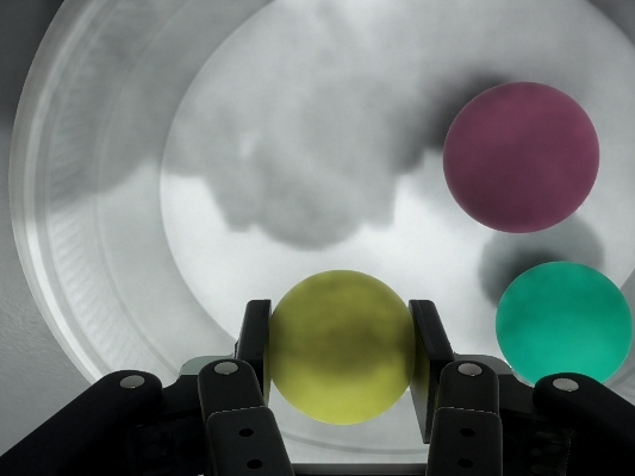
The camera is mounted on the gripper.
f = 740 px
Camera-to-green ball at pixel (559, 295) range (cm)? 21.3 cm
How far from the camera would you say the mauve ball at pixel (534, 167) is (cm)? 17.7 cm
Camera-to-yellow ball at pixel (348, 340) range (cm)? 17.4 cm
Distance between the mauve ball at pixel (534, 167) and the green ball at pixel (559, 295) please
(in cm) 5.2 cm
